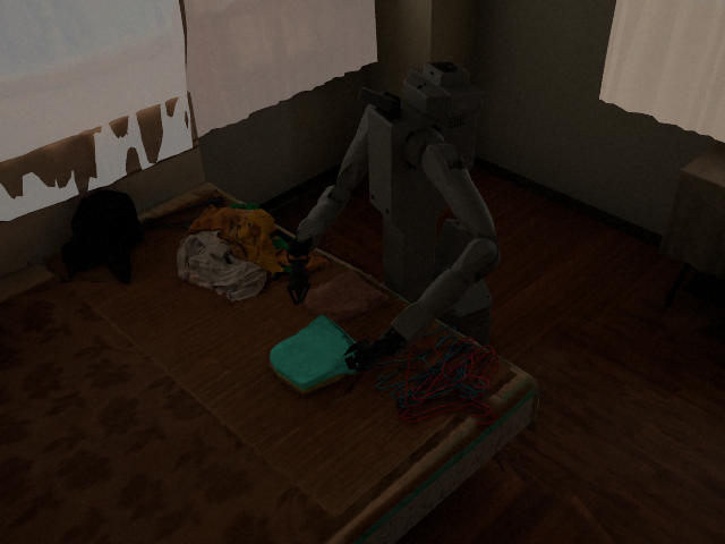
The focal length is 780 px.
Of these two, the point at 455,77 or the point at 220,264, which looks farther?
the point at 220,264

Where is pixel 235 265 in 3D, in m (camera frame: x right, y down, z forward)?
(-0.548, -0.027, 3.364)

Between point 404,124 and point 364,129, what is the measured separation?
1.148ft

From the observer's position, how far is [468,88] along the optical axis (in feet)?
9.513

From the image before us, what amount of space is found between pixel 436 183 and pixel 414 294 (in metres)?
0.719

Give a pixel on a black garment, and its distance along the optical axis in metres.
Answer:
[102,228], 3.460 metres

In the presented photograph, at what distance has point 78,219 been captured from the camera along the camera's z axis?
11.301ft

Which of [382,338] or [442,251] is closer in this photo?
[382,338]

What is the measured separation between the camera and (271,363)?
2889 millimetres

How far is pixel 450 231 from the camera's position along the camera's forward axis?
133.32 inches

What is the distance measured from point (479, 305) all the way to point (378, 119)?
991 millimetres

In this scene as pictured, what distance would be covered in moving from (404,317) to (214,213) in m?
1.346

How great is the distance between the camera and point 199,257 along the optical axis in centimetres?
340.4

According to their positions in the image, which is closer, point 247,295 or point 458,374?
point 458,374

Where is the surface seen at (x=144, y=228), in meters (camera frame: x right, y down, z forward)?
(-1.032, -0.206, 3.699)

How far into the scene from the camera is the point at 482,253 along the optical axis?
260.0 cm

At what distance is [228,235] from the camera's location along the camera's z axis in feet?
11.355

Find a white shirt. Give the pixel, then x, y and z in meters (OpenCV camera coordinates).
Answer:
(206, 251), at (-0.678, -0.091, 3.404)

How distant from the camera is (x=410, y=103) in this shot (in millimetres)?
2965
